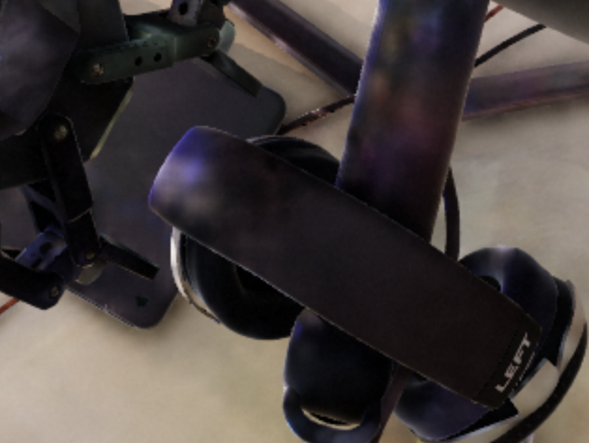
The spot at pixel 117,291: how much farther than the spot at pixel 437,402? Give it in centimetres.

21.2

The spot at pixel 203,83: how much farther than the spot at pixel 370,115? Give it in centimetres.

32.1

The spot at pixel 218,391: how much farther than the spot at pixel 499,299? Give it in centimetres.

28.8

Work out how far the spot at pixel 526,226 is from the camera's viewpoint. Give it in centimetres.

79.3

